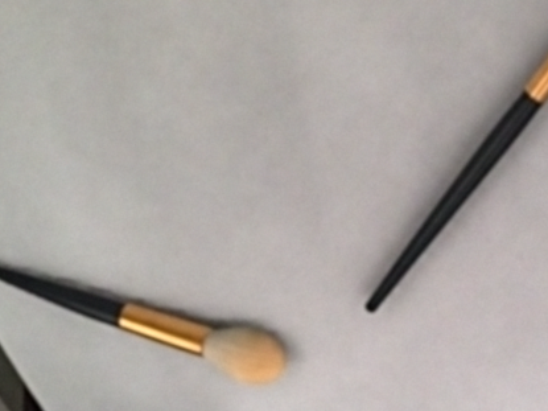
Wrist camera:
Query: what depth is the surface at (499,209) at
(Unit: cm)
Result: around 18.7 centimeters
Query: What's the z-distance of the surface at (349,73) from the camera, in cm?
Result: around 18.3 centimeters
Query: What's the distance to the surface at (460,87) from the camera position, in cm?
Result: around 17.1 centimeters
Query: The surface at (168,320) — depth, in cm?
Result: around 26.6 centimeters
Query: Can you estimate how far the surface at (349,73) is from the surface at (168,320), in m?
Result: around 0.145 meters
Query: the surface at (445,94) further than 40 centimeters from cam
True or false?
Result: false
